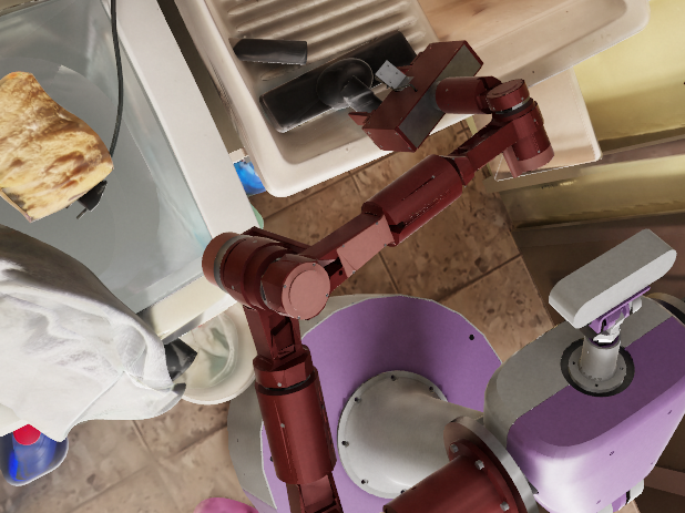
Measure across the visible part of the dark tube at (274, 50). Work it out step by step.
True size ≈ 10.4 cm
Edges: (232, 49), (306, 52)
Size in the image = √((306 - 232)² + (52 - 49)²) = 74 px
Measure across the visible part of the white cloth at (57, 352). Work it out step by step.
True size ≈ 19.1 cm
Edges: (13, 411), (107, 289)
Size in the image = √((107 - 13)² + (411 - 289)²) = 154 px
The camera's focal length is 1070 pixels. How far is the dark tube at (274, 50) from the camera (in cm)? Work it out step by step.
Distance from the camera = focal length × true size / size in the image = 1070 × 10.4 / 74 = 150.4 cm
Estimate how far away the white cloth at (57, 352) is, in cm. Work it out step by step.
Distance from the camera = focal length × true size / size in the image = 1070 × 19.1 / 154 = 132.7 cm
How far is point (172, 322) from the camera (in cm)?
144.0
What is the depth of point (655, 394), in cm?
130.0
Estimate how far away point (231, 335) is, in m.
2.22
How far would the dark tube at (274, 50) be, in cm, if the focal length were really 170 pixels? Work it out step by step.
Distance from the camera = focal length × true size / size in the image = 170 × 10.4 / 74 = 23.9 cm
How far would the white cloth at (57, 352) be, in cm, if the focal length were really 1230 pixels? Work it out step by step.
Distance from the camera = focal length × true size / size in the image = 1230 × 19.1 / 154 = 152.6 cm
